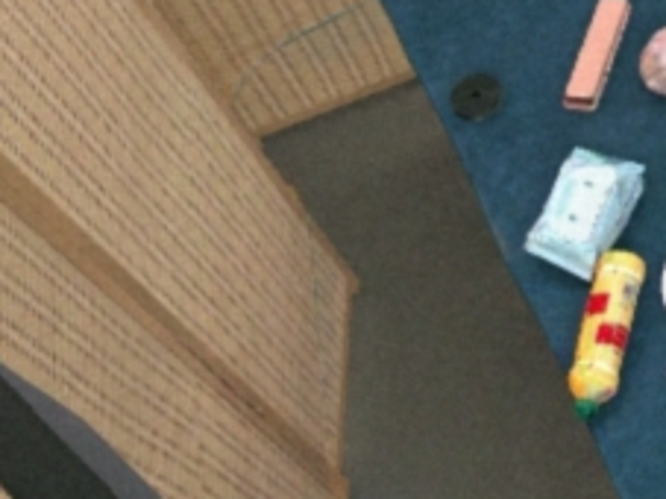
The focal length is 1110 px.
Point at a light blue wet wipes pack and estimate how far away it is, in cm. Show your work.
Location: (576, 245)
Edges: (551, 190), (624, 227)
Size in the image = √((624 - 551)² + (227 - 190)²) = 82 px
Real size ≈ 11.1 cm
Depth = focal length × real size / size in the image = 1110 × 11.1 / 82 = 150.3 cm
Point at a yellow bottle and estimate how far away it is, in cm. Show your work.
Location: (605, 324)
Edges: (588, 398), (625, 252)
Size in the image = √((625 - 588)² + (398 - 252)²) = 151 px
Real size ≈ 21.0 cm
Depth = focal length × real size / size in the image = 1110 × 21.0 / 151 = 154.4 cm
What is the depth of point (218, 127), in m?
1.951
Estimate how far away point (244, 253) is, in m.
1.999
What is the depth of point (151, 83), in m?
1.728
